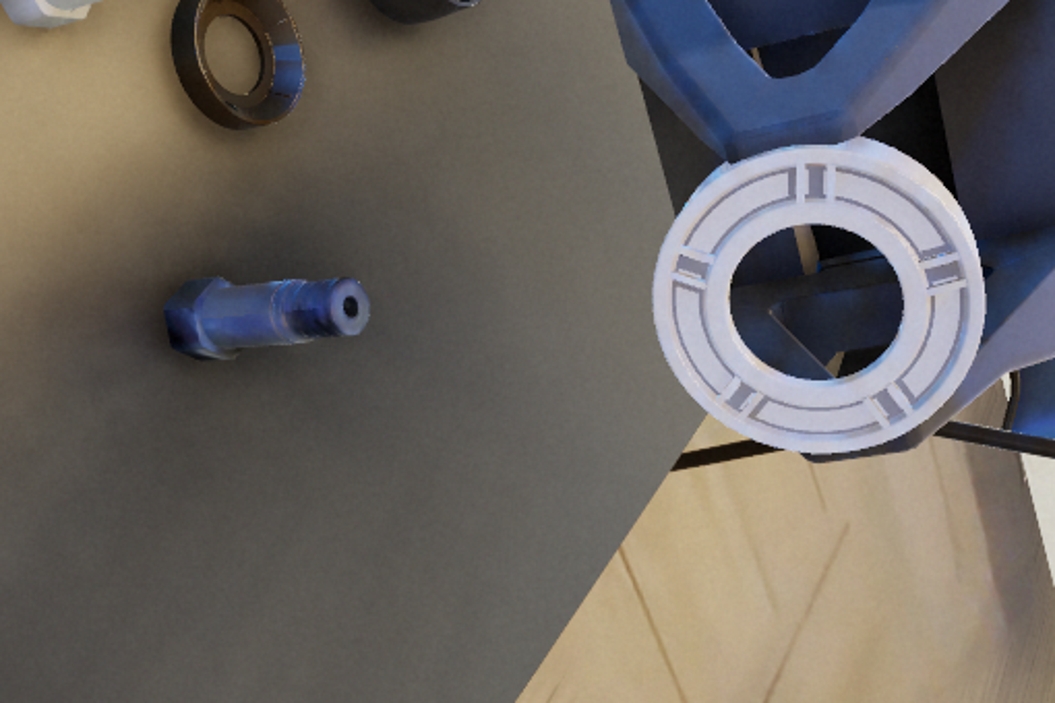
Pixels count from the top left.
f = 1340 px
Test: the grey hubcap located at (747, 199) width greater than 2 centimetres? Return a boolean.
true
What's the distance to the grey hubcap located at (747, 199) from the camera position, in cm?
15.6 centimetres
